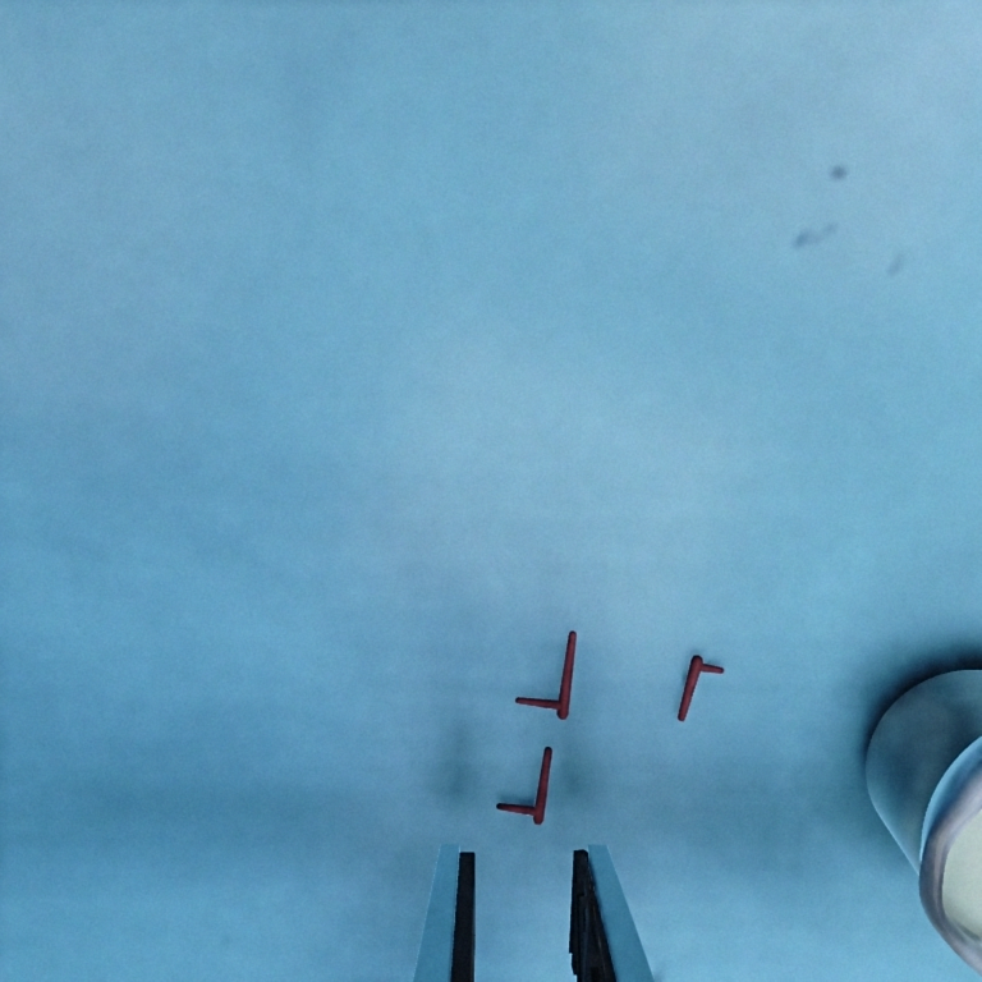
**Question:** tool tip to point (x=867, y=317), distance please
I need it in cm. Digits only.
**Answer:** 13.6

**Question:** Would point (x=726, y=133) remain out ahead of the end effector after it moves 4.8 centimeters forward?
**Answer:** no

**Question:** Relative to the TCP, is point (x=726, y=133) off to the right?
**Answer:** yes

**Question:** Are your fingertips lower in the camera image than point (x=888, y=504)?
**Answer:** yes

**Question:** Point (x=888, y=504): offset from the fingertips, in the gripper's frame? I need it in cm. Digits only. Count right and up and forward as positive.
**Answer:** (+7.9, +7.4, +2.3)

